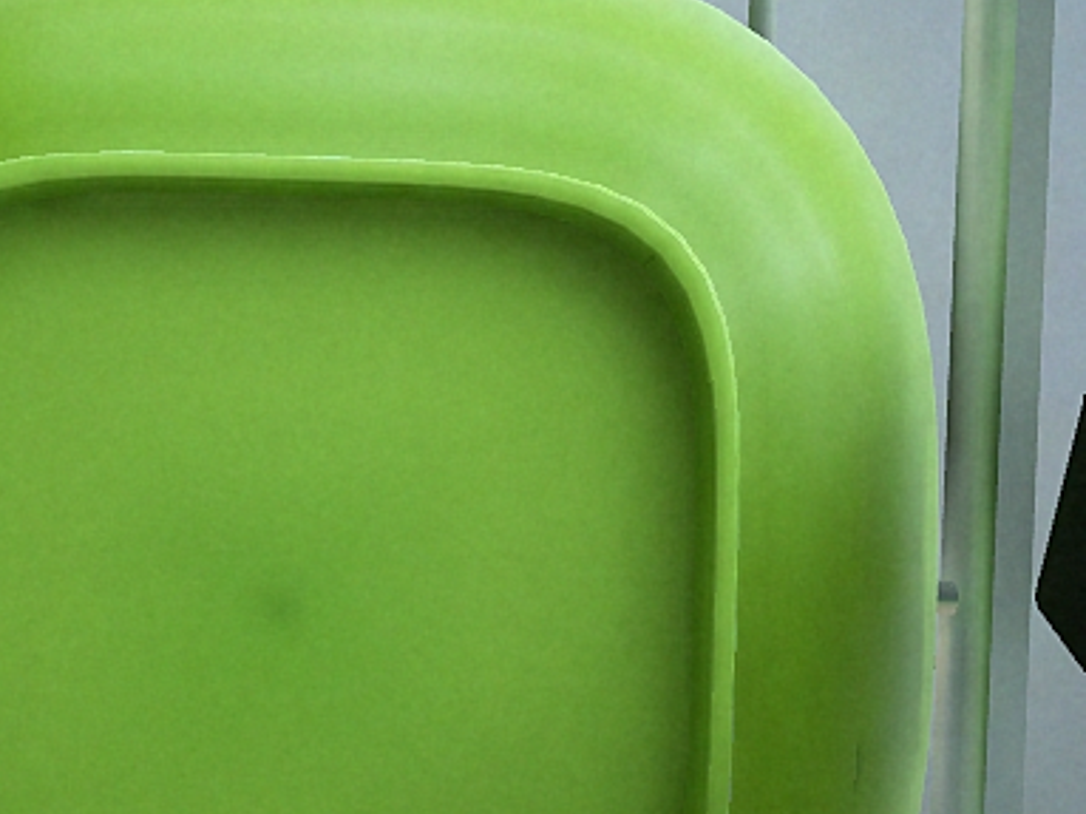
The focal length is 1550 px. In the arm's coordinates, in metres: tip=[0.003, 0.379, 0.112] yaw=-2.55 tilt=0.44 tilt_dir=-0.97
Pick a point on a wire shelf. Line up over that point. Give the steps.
Wire shelf: at (1008, 95)
Where the gripper would land: (355, 414)
Gap right in the picture ~ 0.047 m
Gap up in the picture ~ 0.024 m
Picture right, in the arm's axes = (cos(yaw), sin(yaw)) = (cos(-2.55), sin(-2.55)) = (-0.830, -0.558)
Picture up, in the arm's axes = (-sin(yaw), cos(yaw)) = (0.558, -0.830)
Move = gap right * picture right + gap up * picture up = 0.047 * (-0.830, -0.558) + 0.024 * (0.558, -0.830) = (-0.026, -0.046) m
Target = tip + move = (0.003, 0.379) + (-0.026, -0.046) = (-0.023, 0.333) m
Length of the move = sqrt((-0.026)**2 + (-0.046)**2) = 0.053 m
Lined up to begin with (within 0.02 m)? 0.053 >= 0.02, so no
